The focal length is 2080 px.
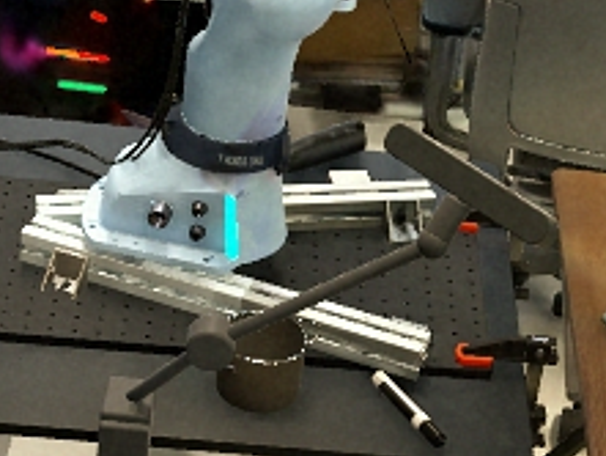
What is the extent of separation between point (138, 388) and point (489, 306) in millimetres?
479

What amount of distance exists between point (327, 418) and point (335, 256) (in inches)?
11.14

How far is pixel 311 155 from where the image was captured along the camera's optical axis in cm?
251.7

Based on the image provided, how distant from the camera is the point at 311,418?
212.8 cm

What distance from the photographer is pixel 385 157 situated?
8.474ft

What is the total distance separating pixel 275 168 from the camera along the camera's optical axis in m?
2.22

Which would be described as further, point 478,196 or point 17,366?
point 17,366

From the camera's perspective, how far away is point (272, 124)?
2.18 m

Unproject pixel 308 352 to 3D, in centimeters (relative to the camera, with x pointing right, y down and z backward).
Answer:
(0.6, 13.2, -220.2)

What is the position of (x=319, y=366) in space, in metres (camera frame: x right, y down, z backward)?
(0.017, 0.147, -2.203)

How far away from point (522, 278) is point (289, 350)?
407 mm

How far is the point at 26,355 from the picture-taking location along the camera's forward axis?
217.1 centimetres

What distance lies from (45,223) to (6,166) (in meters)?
0.22

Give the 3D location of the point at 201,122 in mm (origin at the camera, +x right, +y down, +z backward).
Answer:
(-105, -110, -2171)

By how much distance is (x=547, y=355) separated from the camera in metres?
2.21

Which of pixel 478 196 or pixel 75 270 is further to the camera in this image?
pixel 75 270

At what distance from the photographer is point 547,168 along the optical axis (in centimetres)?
328.3

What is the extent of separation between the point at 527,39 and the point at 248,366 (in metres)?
1.17

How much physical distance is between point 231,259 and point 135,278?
0.11 m

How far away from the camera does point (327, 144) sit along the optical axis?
2528mm
